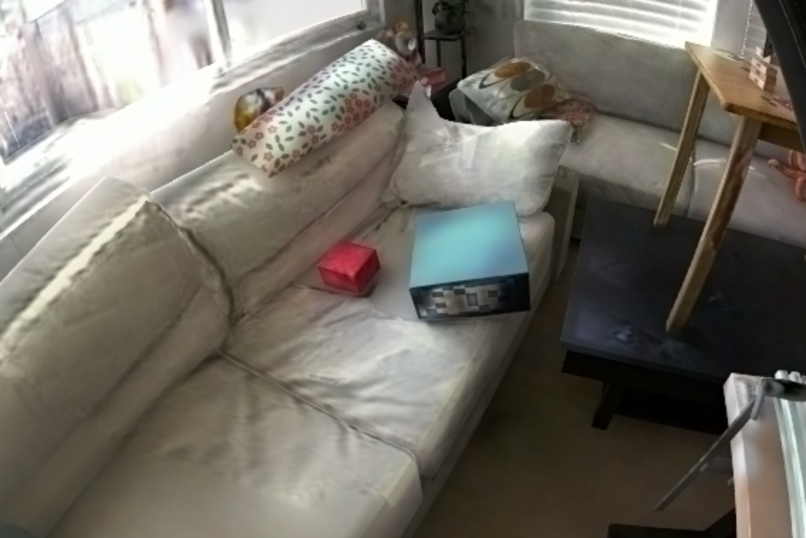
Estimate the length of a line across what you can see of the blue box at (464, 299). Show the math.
Real span ≈ 26.3 cm
Endpoints: (415, 308), (529, 289)
Span in pixels = √((529 - 415)² + (308 - 289)²) = 116 px
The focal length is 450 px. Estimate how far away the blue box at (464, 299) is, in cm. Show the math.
Distance = focal length · real span / span in pixels = 450 · 26.3 / 116 = 102.0 cm
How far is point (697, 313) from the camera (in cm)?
95.0
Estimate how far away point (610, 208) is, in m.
1.280
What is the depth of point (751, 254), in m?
1.100
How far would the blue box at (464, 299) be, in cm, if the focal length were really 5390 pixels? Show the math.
Distance = focal length · real span / span in pixels = 5390 · 26.3 / 116 = 1222.0 cm
